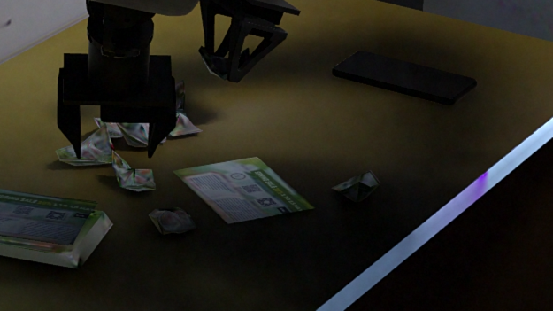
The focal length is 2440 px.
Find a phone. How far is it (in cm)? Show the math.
Pixel: (460, 86)
Endpoints: (341, 62), (468, 93)
Size in pixels = √((468 - 341)² + (93 - 62)²) = 131 px
True size ≈ 16.2 cm
Depth = focal length · true size / size in pixels = 2440 · 16.2 / 131 = 301.7 cm
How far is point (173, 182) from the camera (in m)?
2.590
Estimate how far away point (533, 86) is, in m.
2.866
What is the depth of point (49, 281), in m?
2.372
